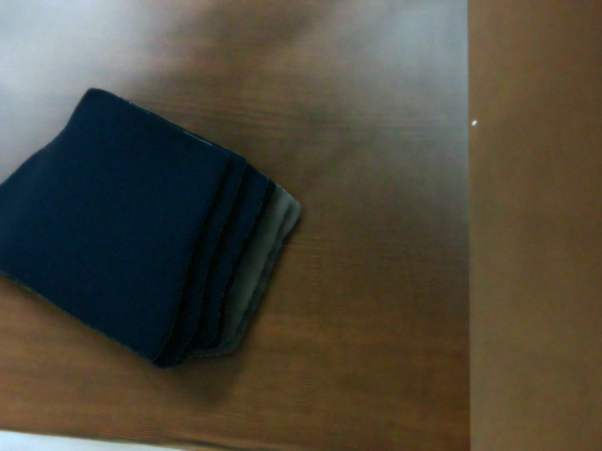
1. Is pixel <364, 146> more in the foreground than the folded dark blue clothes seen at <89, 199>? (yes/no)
no
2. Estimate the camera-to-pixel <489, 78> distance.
591 millimetres
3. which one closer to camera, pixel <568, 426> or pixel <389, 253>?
pixel <568, 426>
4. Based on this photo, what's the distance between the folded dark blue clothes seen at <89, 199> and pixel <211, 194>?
137 millimetres
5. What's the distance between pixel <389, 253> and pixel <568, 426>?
262 millimetres
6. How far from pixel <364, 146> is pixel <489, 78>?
167 millimetres
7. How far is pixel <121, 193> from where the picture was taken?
516 millimetres
